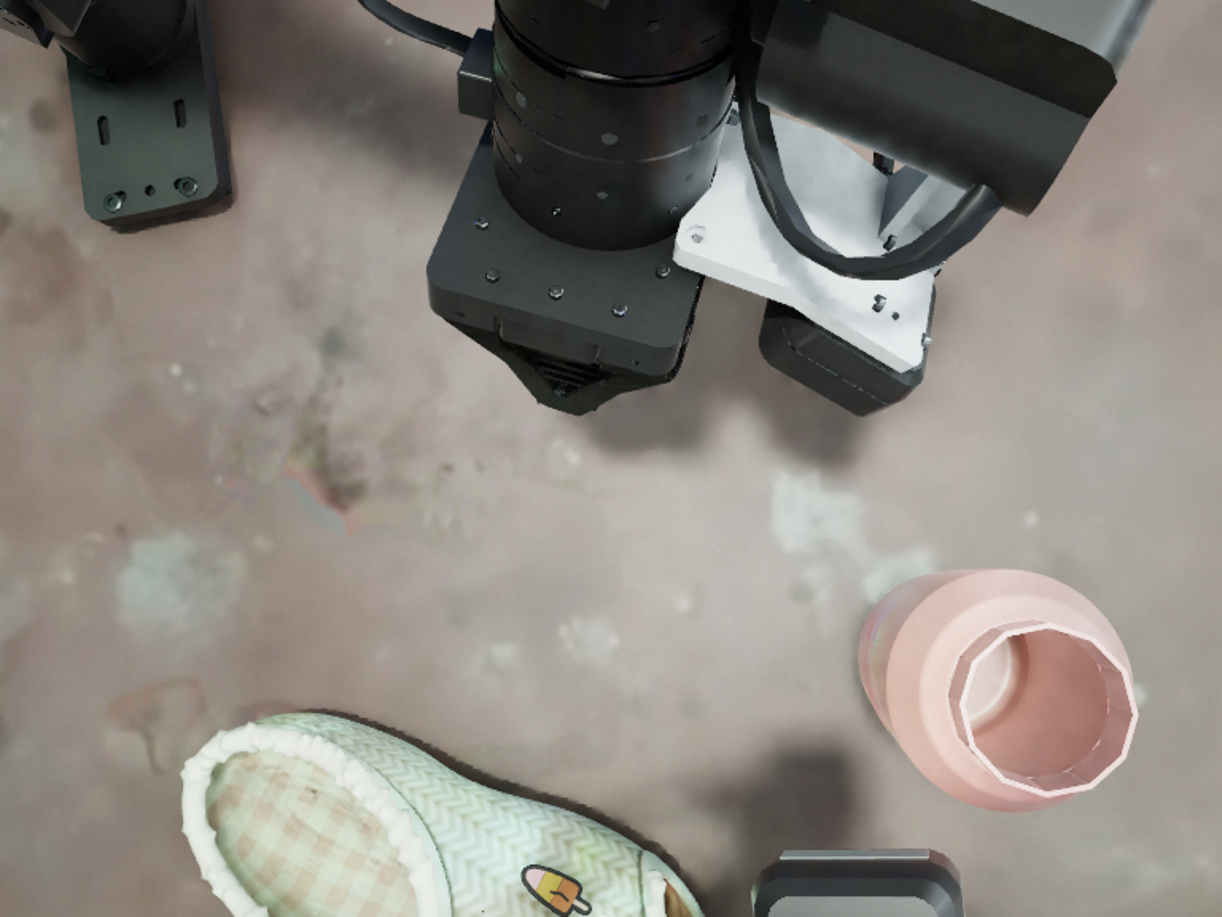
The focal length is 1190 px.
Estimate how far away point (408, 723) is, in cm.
56.3
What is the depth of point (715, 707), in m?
0.545
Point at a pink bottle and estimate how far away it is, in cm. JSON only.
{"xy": [1020, 728], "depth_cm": 48.7}
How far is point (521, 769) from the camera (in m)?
0.554
